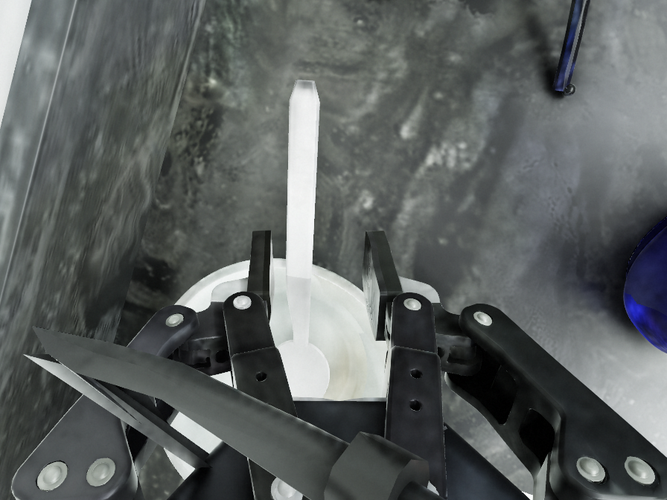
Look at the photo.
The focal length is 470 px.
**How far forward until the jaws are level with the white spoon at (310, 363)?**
1.3 cm

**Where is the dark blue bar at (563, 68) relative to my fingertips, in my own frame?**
right by 11.6 cm, up by 5.2 cm and forward by 7.2 cm

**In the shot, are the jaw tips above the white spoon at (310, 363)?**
yes

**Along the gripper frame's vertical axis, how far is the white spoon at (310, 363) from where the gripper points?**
down by 7.9 cm

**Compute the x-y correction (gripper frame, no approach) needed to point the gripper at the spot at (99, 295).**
left by 10.8 cm and down by 5.2 cm

